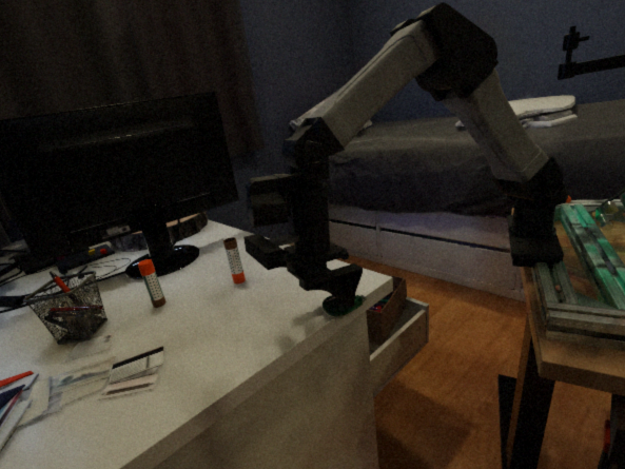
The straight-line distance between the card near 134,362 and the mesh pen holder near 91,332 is 15 centimetres.
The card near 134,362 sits 49 centimetres from the camera.
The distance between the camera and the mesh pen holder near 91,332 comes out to 57 centimetres.
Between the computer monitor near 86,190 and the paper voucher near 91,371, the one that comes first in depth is the paper voucher.
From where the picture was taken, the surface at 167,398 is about 42 centimetres away.
